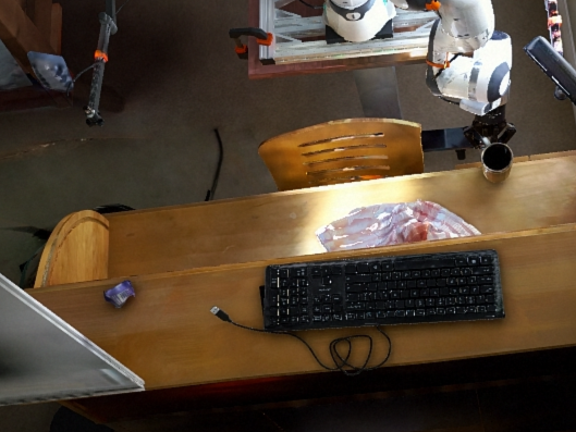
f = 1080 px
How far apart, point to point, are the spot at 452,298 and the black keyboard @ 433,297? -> Just about 0.1 feet.
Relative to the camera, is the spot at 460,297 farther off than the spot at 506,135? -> no
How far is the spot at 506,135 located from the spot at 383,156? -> Somewhere around 1.0 feet.
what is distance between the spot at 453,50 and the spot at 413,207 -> About 1.4 feet.
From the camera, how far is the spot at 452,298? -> Close to 6.6 feet.
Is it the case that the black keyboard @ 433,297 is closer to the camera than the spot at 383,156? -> yes
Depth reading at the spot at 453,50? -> 7.5 feet, roughly.
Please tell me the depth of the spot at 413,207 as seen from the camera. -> I'd say 8.3 feet.
